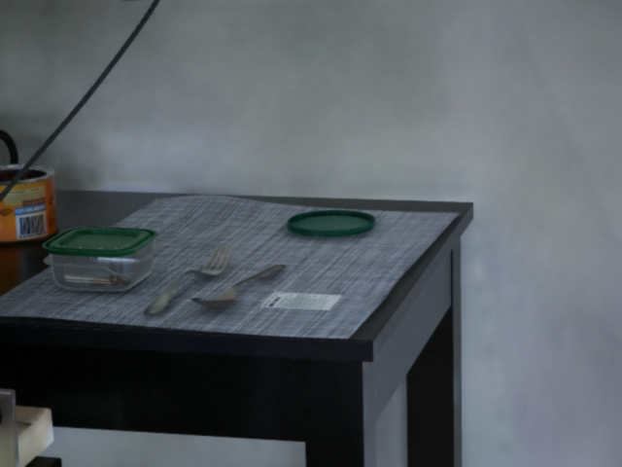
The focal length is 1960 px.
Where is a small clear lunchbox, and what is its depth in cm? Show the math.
Position in the image: (137, 263)
Edge pixels: (52, 276), (153, 263)
Apparent span = √((153 - 52)² + (276 - 263)²) = 102 px
Actual span ≈ 9.2 cm
Depth = focal length · actual span / apparent span = 1960 · 9.2 / 102 = 176.8 cm
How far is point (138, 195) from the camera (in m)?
2.117
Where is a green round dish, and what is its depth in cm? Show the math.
Position in the image: (316, 219)
Edge pixels: (286, 223), (374, 223)
Apparent span = 374 - 286 = 88 px
Actual span ≈ 8.7 cm
Depth = focal length · actual span / apparent span = 1960 · 8.7 / 88 = 193.8 cm
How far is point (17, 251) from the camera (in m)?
1.888
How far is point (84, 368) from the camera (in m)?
1.655
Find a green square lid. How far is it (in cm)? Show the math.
Position in the image: (123, 242)
Edge pixels: (45, 242), (151, 242)
Apparent span = 151 - 45 = 106 px
Actual span ≈ 9.5 cm
Depth = focal length · actual span / apparent span = 1960 · 9.5 / 106 = 175.7 cm
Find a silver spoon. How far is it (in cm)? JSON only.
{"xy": [227, 298], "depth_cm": 168.6}
